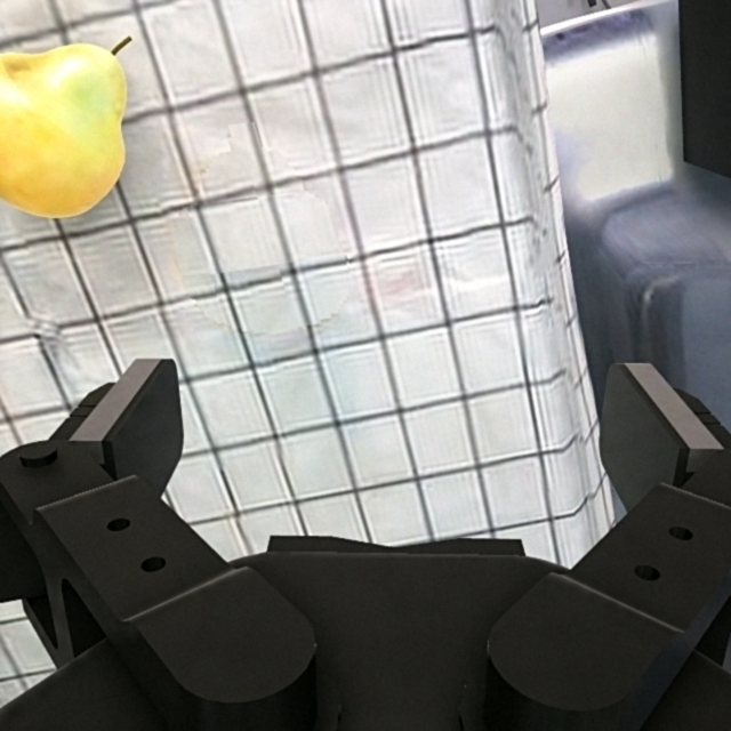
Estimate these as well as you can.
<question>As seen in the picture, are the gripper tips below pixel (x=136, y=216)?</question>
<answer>Yes.</answer>
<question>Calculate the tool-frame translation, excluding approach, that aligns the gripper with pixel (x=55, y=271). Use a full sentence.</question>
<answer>To center pixel (x=55, y=271) on the tool axis, the gripper moves 181 millimeters left and 44 millimeters down.</answer>
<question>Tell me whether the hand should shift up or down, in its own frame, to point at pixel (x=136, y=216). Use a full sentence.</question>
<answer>In the end effector's frame, pointing straight at pixel (x=136, y=216) requires the gripper to move down.</answer>
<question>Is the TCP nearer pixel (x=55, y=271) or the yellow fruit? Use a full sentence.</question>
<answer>Checking pixel (x=55, y=271) against the yellow fruit, the one nearer my gripper is the yellow fruit.</answer>
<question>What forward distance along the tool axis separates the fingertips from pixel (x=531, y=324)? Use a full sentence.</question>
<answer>Along the tool axis, pixel (x=531, y=324) sits beyond the tool tip by 257 millimeters.</answer>
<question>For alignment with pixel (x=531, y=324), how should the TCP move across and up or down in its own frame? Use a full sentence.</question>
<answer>The in-plane displacement from the gripper axis to pixel (x=531, y=324) amounts to 82 millimeters right and 75 millimeters down.</answer>
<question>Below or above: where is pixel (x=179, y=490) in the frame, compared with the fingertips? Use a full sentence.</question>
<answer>In the frame, pixel (x=179, y=490) is below the fingertips.</answer>
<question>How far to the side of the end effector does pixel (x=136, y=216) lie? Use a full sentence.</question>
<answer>In the left-right direction, pixel (x=136, y=216) is displaced from the claw by 133 millimeters left.</answer>
